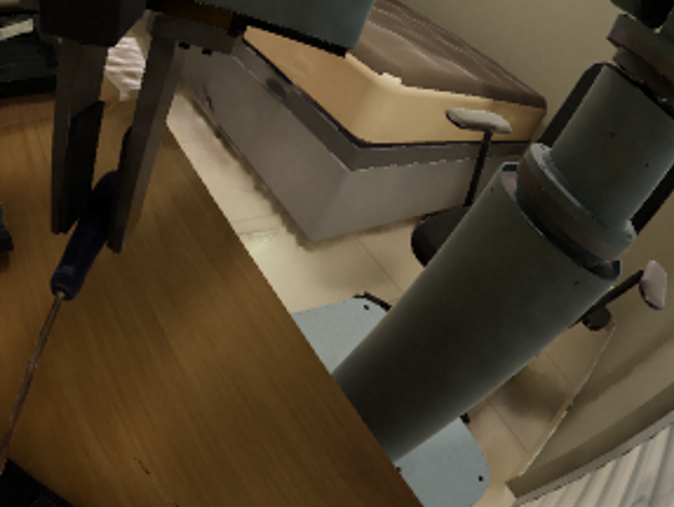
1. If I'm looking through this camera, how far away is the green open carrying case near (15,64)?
29.3 centimeters
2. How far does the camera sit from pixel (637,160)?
28.1 centimeters
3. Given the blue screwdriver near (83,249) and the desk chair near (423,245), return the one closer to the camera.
The blue screwdriver
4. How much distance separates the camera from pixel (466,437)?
78.3 centimeters
